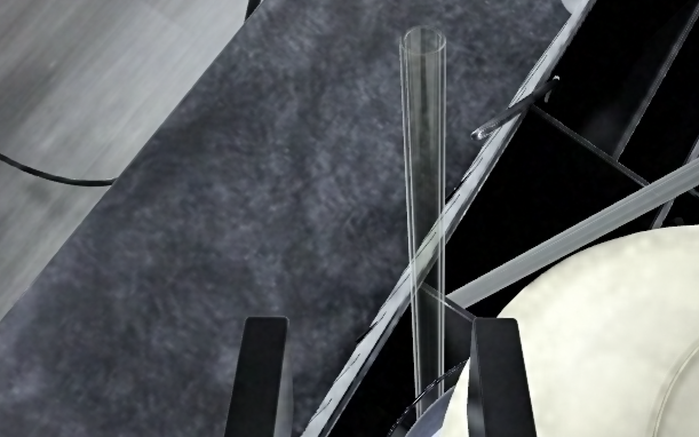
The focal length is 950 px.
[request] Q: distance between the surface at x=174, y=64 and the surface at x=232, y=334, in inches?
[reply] 40.4 in
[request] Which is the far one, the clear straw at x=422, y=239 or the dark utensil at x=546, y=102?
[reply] The dark utensil
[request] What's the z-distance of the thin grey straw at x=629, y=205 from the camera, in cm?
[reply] 31.9 cm
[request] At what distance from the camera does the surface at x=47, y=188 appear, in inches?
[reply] 51.8 in
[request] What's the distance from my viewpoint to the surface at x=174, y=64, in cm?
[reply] 140.2 cm
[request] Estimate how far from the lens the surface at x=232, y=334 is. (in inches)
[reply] 17.1 in
